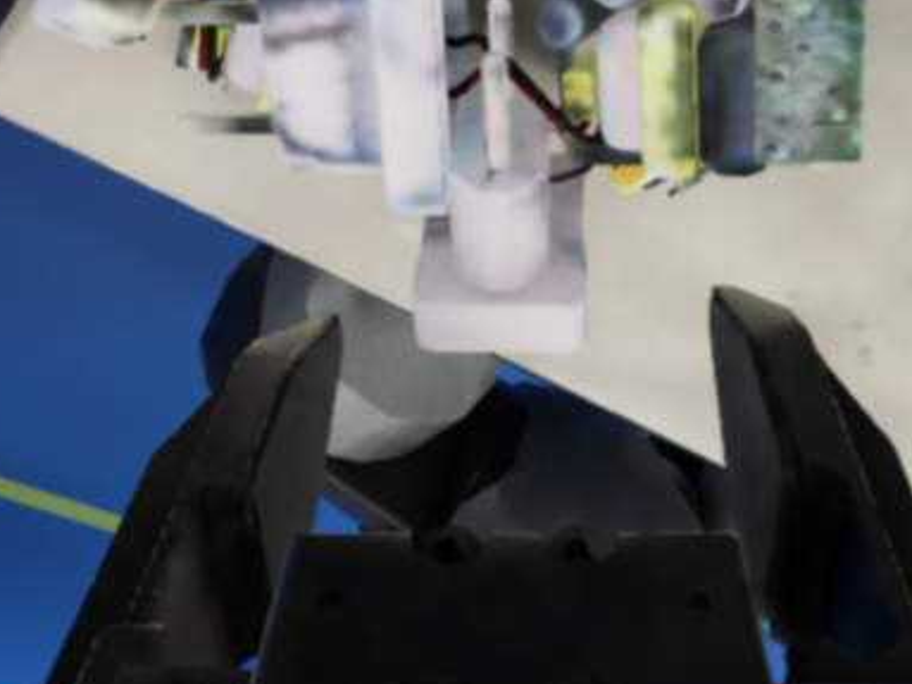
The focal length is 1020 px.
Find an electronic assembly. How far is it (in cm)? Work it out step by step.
Position in the image: (670, 25)
Edges: (543, 40), (864, 27)
Apparent size = √((864 − 543)² + (40 − 27)²) = 321 px
Real size ≈ 4.5 cm
Distance from the camera = focal length × real size ÷ apparent size = 1020 × 4.5 ÷ 321 = 14.3 cm
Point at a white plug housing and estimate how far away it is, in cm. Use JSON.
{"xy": [539, 268], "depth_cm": 16.4}
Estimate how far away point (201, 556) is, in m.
0.11
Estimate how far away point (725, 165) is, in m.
0.15
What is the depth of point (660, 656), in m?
0.07
